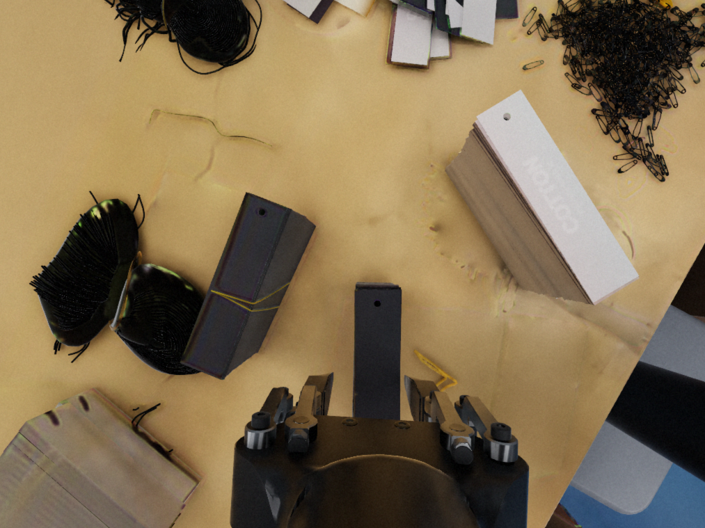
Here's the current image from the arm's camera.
Could you estimate how far the spot at pixel [107, 391] is from the camera? Tell me briefly.
Answer: About 31.2 centimeters.
For this image, determine the depth of the dark tag at pixel [378, 321]. Tell me briefly.
Answer: 22.8 centimeters.
Compute the depth of the spot at pixel [692, 389] in camera coordinates. Tell me briefly.
Answer: Looks like 47.8 centimeters.
Depth to the spot at pixel [216, 506], please. Tell me briefly.
Answer: About 30.7 centimeters from the camera.
Distance to the spot at pixel [397, 17] exceeds distance to the spot at pixel [452, 497] by how much? Tell me briefly.
Answer: The gap is 23.1 centimeters.
